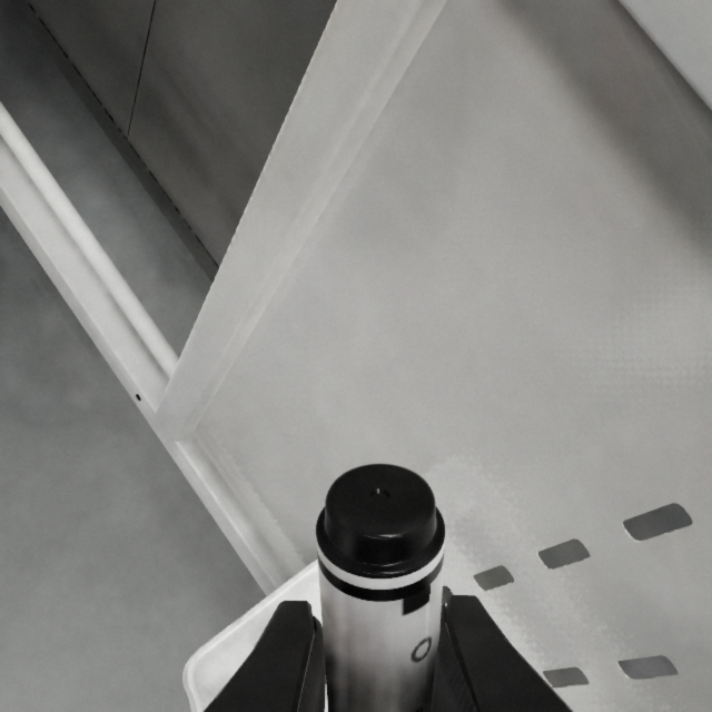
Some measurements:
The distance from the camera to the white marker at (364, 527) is 9 cm.
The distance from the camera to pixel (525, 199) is 19 cm.
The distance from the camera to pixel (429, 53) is 20 cm.
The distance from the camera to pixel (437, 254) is 23 cm.
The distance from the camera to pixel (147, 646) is 75 cm.
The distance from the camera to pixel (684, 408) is 19 cm.
